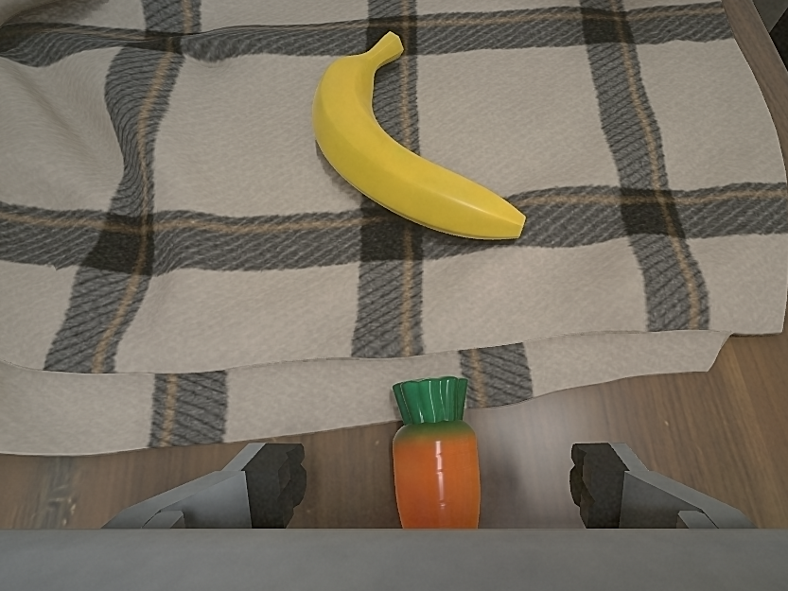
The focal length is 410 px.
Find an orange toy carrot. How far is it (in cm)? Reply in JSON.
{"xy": [430, 414], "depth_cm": 17.7}
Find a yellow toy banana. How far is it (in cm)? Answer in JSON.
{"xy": [464, 214], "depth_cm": 21.4}
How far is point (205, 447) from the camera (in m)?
0.207
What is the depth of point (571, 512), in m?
0.198
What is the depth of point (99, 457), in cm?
20.6
